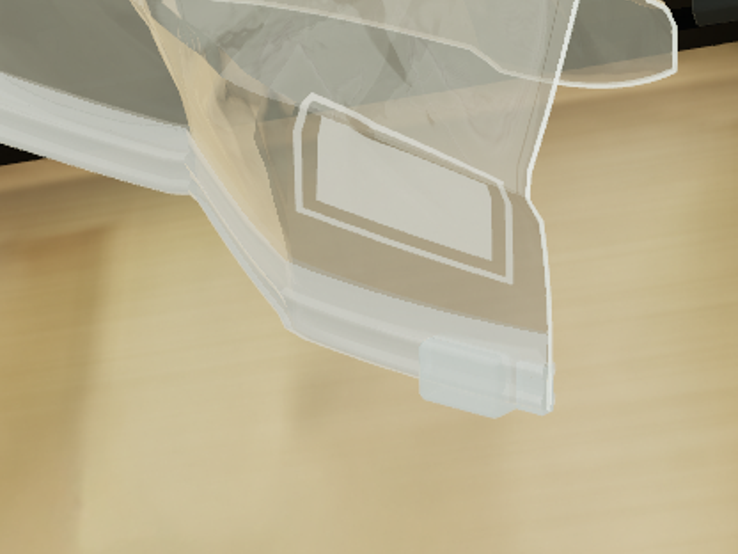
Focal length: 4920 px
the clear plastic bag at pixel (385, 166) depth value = 759 millimeters
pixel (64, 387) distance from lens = 1019 millimeters
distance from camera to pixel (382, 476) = 978 millimeters
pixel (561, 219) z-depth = 1017 millimeters
